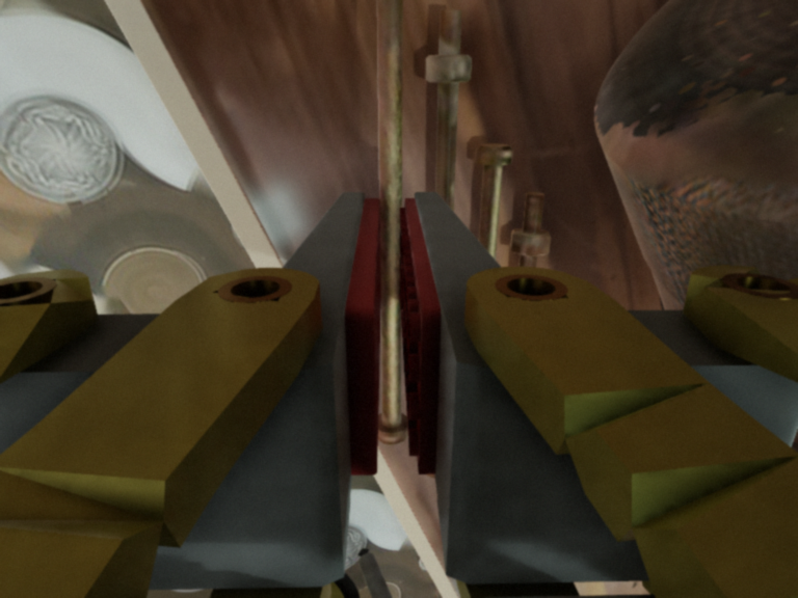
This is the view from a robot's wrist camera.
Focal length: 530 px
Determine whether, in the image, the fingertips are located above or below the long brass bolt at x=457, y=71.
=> Below.
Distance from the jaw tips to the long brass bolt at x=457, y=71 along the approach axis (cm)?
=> 1.5 cm.
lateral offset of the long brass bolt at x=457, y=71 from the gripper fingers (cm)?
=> 1.4 cm to the right.
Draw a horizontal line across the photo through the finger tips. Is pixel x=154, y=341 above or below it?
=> Below.
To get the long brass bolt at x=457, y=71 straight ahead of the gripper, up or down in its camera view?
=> Up.
